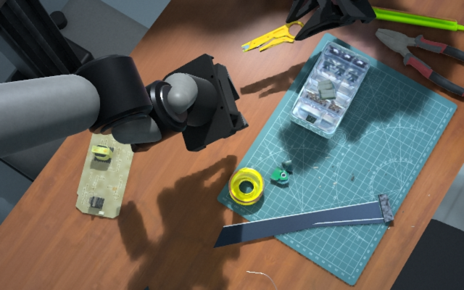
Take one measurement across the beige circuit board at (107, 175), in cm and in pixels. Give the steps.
True span ~ 6.6 cm
Edge pixels: (82, 169), (126, 180)
Apparent span = sqrt((126 - 82)**2 + (180 - 169)**2) = 45 px
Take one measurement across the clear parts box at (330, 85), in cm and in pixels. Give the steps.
True span ~ 13.3 cm
Edge pixels: (308, 128), (350, 50)
Apparent span = sqrt((350 - 308)**2 + (128 - 50)**2) = 89 px
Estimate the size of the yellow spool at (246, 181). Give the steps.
True span ~ 5.3 cm
Edge pixels: (246, 167), (246, 205)
Apparent span = 205 - 167 = 38 px
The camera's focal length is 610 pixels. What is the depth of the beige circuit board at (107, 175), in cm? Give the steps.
Depth = focal length * true span / apparent span = 610 * 6.6 / 45 = 89.5 cm
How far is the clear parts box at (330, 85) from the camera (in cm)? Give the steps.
Depth = focal length * true span / apparent span = 610 * 13.3 / 89 = 91.2 cm
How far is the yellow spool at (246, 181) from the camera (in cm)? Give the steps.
Depth = focal length * true span / apparent span = 610 * 5.3 / 38 = 85.1 cm
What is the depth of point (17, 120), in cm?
48.6
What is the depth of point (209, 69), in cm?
71.7
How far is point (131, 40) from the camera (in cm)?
152.4
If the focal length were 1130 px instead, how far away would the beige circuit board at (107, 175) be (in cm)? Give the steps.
Depth = focal length * true span / apparent span = 1130 * 6.6 / 45 = 165.7 cm
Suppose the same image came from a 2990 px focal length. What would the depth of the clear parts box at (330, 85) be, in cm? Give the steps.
Depth = focal length * true span / apparent span = 2990 * 13.3 / 89 = 446.8 cm
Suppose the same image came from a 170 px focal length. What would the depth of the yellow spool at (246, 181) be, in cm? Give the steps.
Depth = focal length * true span / apparent span = 170 * 5.3 / 38 = 23.7 cm
